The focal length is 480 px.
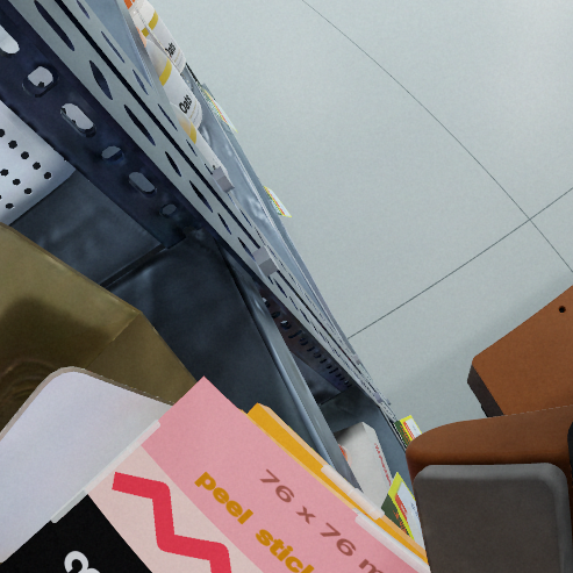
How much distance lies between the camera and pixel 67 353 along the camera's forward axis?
0.587 feet

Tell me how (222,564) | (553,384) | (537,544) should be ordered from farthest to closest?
(553,384) → (222,564) → (537,544)

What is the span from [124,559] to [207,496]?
2.1cm

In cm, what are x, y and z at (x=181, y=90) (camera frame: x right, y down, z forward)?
(-16.3, -30.8, 70.6)

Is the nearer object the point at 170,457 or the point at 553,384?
the point at 170,457

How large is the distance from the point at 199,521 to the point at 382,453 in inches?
18.15

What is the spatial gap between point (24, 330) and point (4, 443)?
0.207 ft

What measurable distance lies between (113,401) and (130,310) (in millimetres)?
67

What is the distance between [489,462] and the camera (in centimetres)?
6.2

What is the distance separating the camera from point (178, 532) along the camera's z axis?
0.08 m

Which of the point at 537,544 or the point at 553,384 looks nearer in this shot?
the point at 537,544

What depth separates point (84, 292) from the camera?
16.7cm

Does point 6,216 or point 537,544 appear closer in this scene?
point 537,544

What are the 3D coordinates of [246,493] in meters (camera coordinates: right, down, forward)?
(-0.007, 0.038, 0.083)

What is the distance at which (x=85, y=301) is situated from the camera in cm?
17.0

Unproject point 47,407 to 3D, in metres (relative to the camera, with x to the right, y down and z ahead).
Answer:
(-0.060, 0.032, 0.110)

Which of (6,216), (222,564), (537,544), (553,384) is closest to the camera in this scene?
(537,544)

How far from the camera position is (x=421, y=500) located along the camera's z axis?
67 mm

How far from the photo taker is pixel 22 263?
142 millimetres

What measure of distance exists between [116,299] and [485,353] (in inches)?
24.41

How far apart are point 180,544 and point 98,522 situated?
0.056 ft

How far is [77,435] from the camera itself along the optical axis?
0.12 metres

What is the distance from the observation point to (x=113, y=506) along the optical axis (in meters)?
0.08
